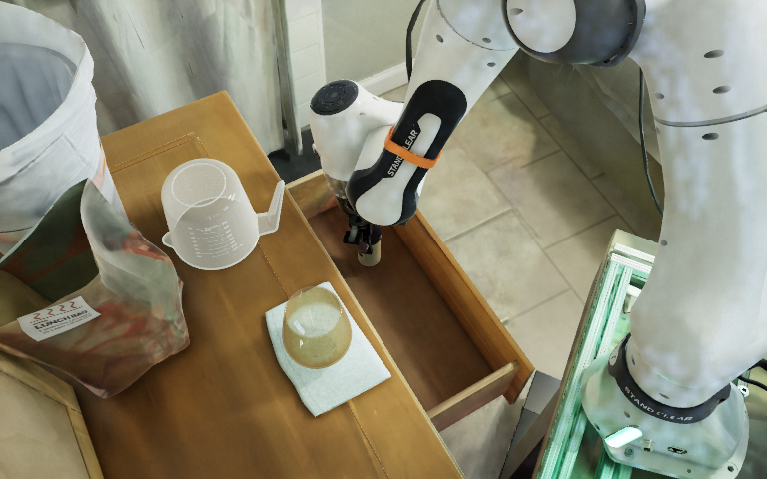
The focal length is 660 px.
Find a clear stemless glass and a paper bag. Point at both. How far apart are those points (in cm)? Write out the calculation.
Clear stemless glass: pixel (309, 326), depth ≈ 90.0 cm
Paper bag: pixel (116, 285), depth ≈ 71.9 cm
Offset in the image plane ≈ 20.0 cm
Depth offset = 90.0 - 71.9 = 18.1 cm
Distance = √(offset in the image plane² + depth offset²) = √(20.0² + 18.1²) = 27.0 cm
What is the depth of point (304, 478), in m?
0.82
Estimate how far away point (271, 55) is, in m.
1.82
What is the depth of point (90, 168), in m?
0.80
